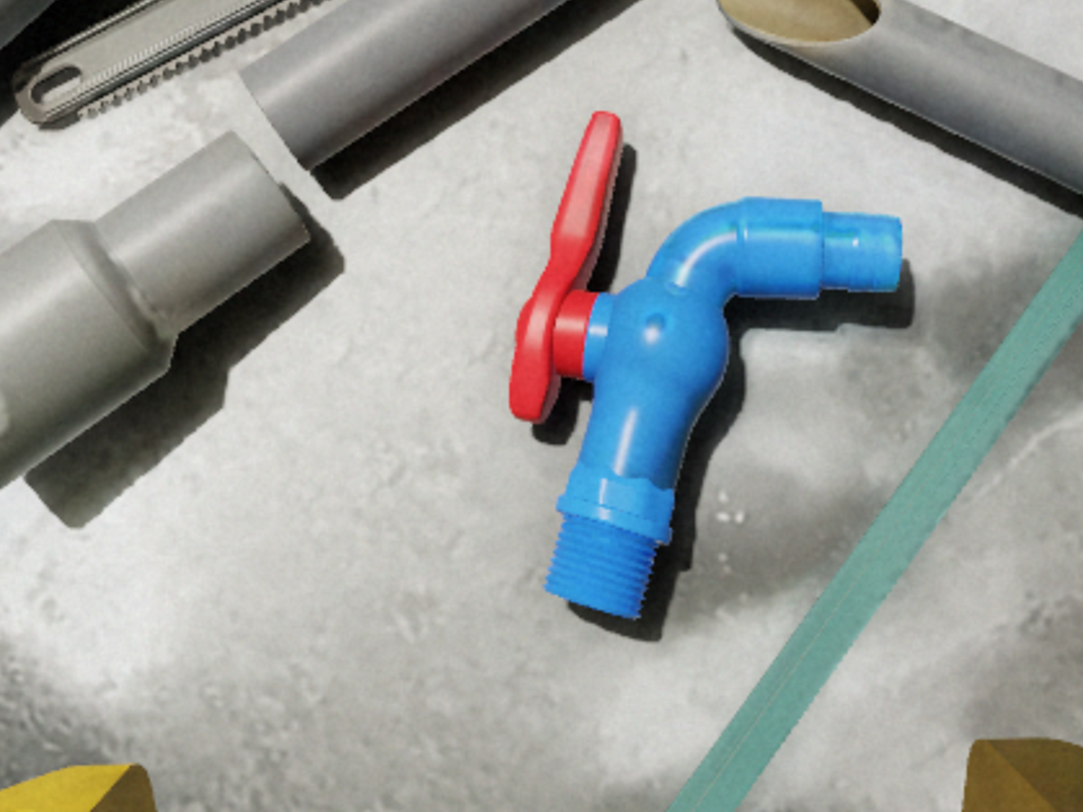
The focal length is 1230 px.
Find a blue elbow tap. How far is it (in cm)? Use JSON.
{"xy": [655, 363], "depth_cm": 24.9}
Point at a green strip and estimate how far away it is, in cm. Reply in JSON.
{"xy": [993, 391], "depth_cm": 26.8}
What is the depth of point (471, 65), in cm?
29.7
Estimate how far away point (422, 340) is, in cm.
28.3
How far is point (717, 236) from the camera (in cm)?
25.7
